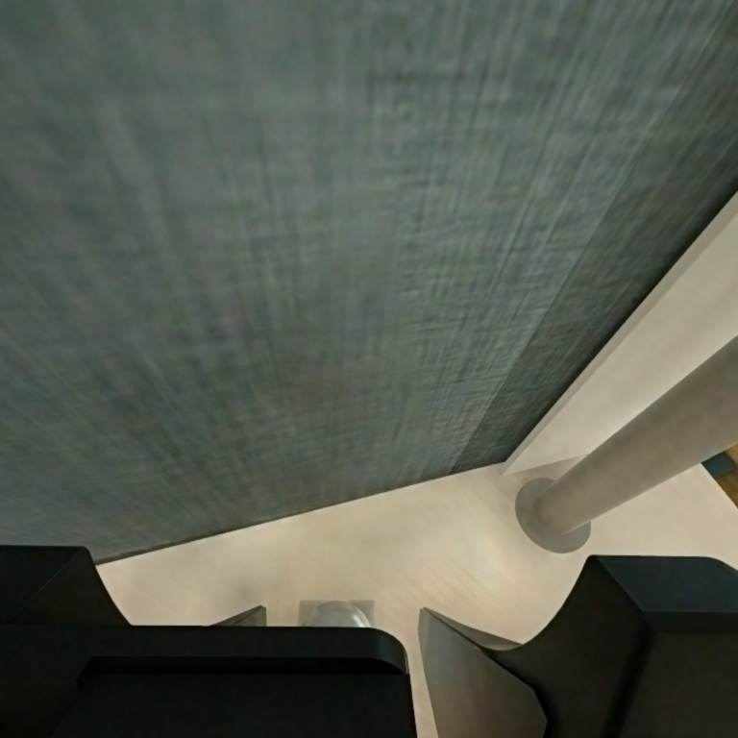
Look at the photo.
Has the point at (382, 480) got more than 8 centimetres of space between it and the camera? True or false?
True.
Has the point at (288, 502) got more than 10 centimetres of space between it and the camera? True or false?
True.
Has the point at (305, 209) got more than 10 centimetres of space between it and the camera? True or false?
False.
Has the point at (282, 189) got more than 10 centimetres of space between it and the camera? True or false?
False.
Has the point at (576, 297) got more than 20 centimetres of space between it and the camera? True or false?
False.
